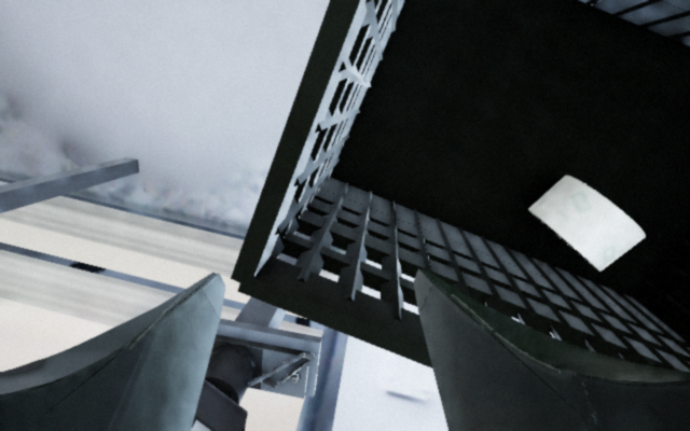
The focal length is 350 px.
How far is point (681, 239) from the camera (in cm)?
41.6
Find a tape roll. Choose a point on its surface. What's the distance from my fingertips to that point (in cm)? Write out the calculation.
Where the fingertips would meet: pixel (318, 267), depth ~ 13.9 cm
Tape roll: pixel (570, 212), depth ~ 34.8 cm
Ahead = object depth - fingertip depth = 34.8 - 13.9 = 20.9 cm
Right of the fingertips ~ 23.7 cm
Down from the fingertips ~ -2.4 cm
Distance = sqrt(ahead**2 + right**2 + down**2) = sqrt(20.9**2 + 23.7**2 + (-2.4)**2) = 31.7 cm
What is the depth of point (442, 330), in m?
0.115
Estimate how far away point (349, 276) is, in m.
0.236
